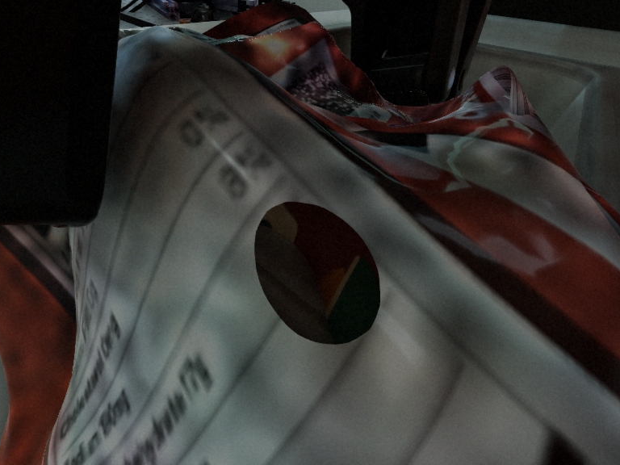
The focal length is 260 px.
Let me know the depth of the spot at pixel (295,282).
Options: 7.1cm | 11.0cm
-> 7.1cm
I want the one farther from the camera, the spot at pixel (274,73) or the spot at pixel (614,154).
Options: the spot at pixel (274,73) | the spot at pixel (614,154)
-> the spot at pixel (614,154)
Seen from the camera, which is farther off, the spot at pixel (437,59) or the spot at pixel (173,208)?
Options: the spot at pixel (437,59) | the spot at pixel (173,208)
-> the spot at pixel (437,59)
